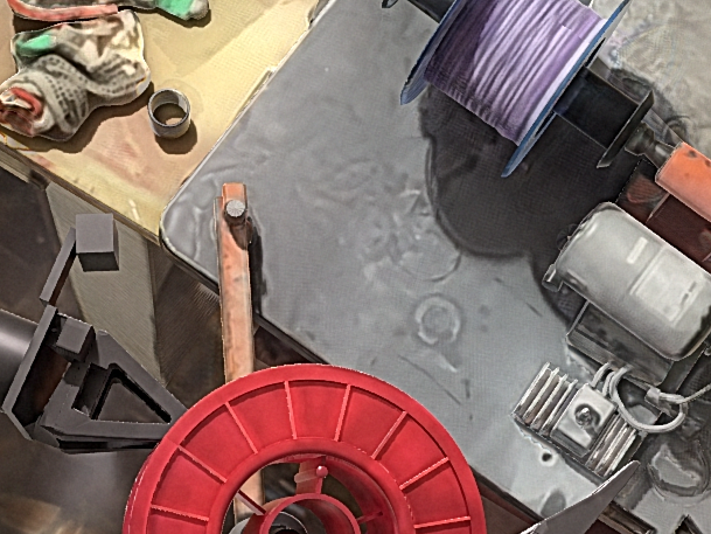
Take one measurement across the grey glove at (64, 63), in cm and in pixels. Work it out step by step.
True span ≈ 8.1 cm
Opposite edges: (56, 24), (78, 127)
Span in pixels = sqrt((78 - 56)^2 + (127 - 24)^2) = 105 px
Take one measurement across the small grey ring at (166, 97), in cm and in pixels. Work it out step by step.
True span ≈ 4.0 cm
Opposite edges: (168, 87), (168, 138)
Span in pixels = 138 - 87 = 51 px
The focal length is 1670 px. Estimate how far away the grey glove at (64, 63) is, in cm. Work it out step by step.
Distance = focal length * true span / span in pixels = 1670 * 8.1 / 105 = 128.8 cm
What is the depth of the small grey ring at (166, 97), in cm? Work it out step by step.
Distance = focal length * true span / span in pixels = 1670 * 4.0 / 51 = 131.0 cm
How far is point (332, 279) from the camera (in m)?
1.266
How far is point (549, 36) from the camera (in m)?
1.155
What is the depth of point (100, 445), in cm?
100.5
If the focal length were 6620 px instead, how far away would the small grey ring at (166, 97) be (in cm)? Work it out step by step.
Distance = focal length * true span / span in pixels = 6620 * 4.0 / 51 = 519.2 cm
